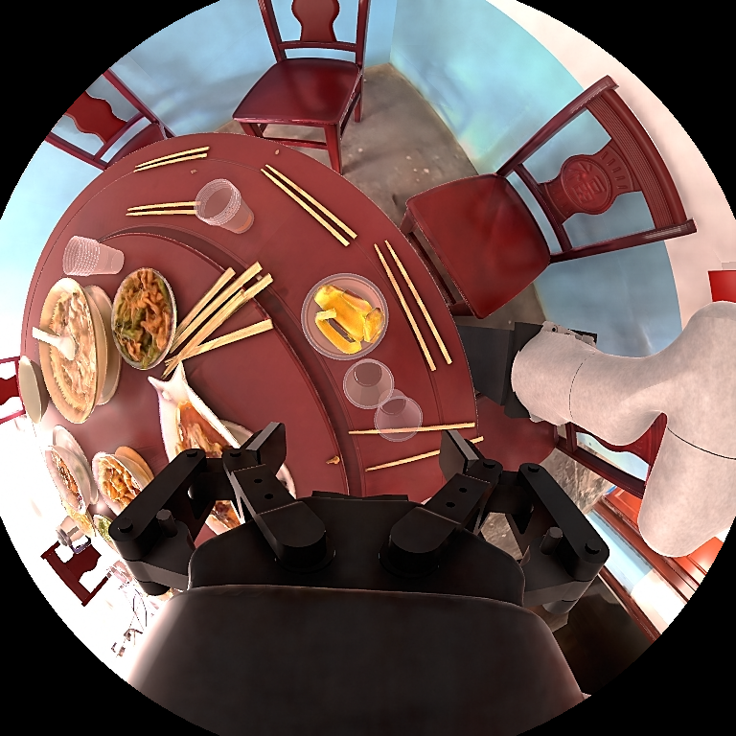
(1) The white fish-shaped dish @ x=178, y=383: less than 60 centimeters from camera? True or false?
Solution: True.
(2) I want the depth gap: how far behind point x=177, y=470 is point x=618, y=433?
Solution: 13.4 centimeters.
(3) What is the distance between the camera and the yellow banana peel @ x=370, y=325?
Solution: 36.2 centimeters.
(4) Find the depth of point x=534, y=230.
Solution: 71.5 centimeters.
